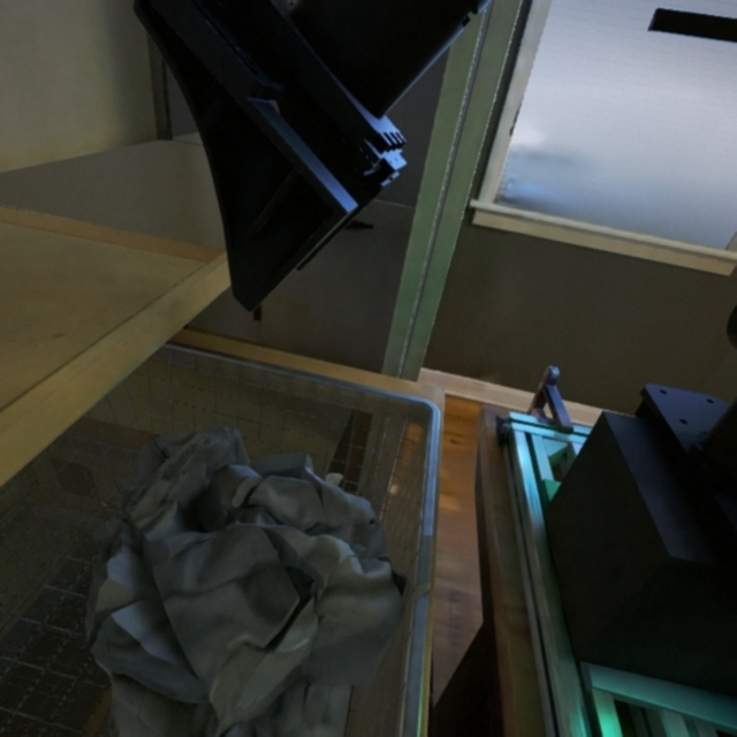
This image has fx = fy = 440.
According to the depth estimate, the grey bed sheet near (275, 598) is 31.1 cm from the camera.
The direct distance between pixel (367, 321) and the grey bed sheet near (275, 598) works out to 169.0 cm.
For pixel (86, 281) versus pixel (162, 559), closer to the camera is pixel (162, 559).
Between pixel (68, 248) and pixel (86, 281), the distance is 9.3 cm.
